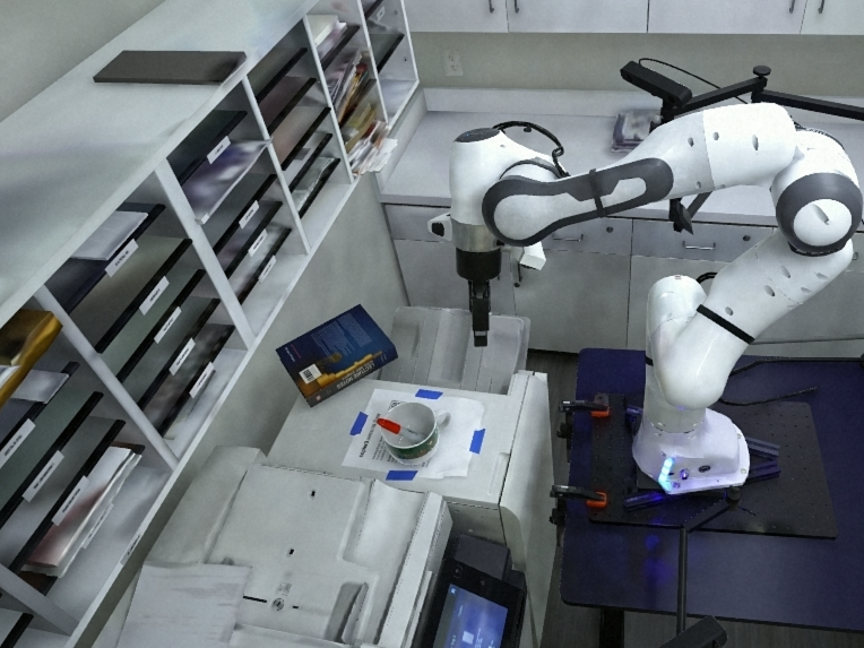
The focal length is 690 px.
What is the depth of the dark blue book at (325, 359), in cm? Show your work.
Actual size ≈ 24.2 cm
Edges: (293, 378), (380, 327)
Apparent size = √((380 - 293)² + (378 - 327)²) = 101 px
Depth = focal length · actual size / apparent size = 690 · 24.2 / 101 = 165.3 cm
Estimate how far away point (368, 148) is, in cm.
165.4
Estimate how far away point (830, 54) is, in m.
2.426
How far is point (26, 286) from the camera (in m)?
0.792
